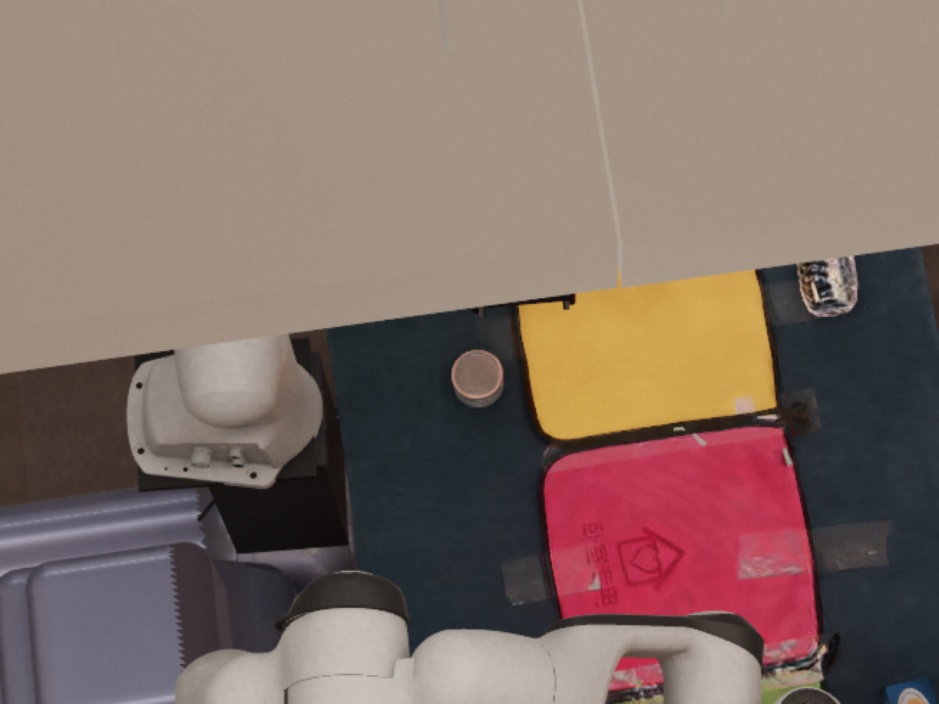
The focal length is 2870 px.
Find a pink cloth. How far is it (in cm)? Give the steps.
Pixel: (617, 515)
Edge pixels: (547, 464), (888, 563)
Apparent size = √((888 - 547)² + (563 - 464)²) = 355 px
Real size ≈ 41.0 cm
Distance from the camera = focal length · real size / apparent size = 2870 · 41.0 / 355 = 331.5 cm
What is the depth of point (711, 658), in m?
2.770
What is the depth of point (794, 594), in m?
3.285
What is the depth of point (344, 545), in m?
3.629
